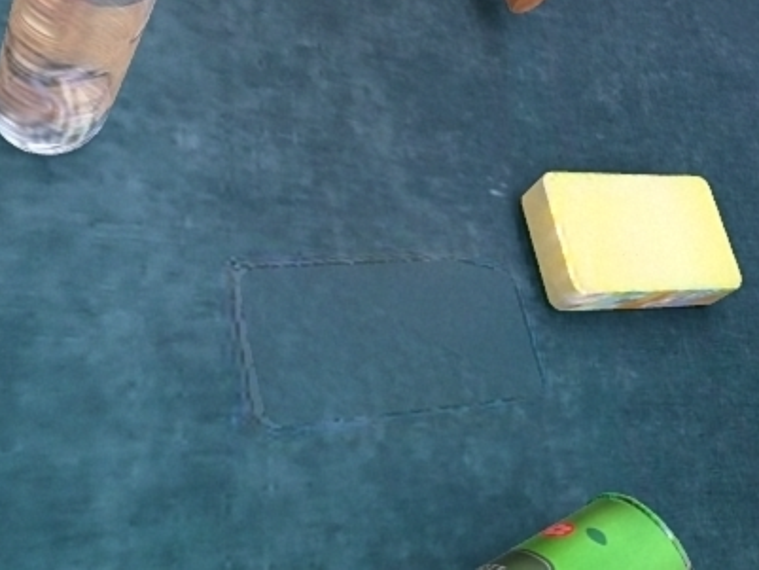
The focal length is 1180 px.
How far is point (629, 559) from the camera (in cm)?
49.0
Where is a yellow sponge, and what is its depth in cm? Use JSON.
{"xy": [627, 256], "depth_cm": 62.2}
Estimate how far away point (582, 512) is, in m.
0.52
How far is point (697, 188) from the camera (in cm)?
66.6
